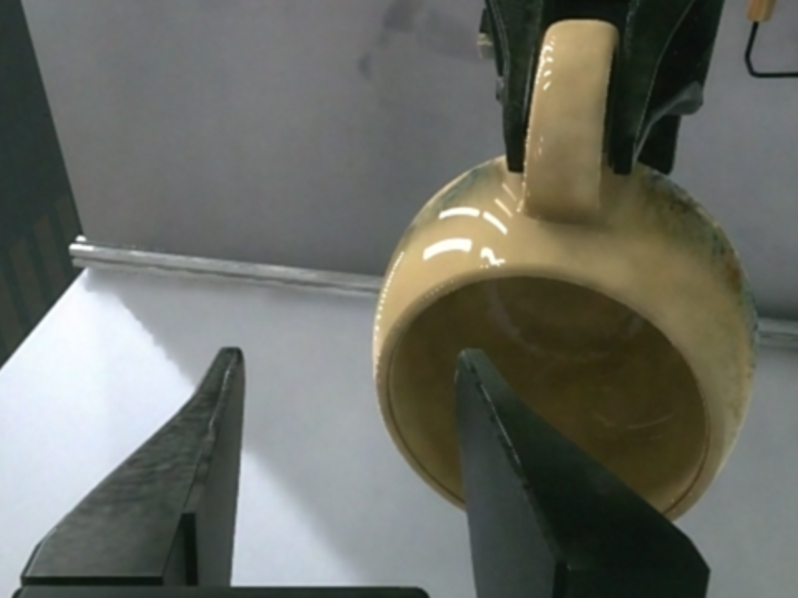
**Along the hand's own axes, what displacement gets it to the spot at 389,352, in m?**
0.011 m to the right / 0.005 m up / 0.016 m forward.

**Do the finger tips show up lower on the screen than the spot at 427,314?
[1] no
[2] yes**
[2] yes

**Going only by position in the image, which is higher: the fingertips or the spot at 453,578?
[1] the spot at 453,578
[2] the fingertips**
[2] the fingertips

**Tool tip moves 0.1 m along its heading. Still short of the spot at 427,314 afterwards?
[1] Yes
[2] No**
[2] No

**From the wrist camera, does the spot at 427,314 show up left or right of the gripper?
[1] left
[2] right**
[2] right

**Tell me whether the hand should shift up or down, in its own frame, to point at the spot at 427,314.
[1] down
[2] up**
[1] down

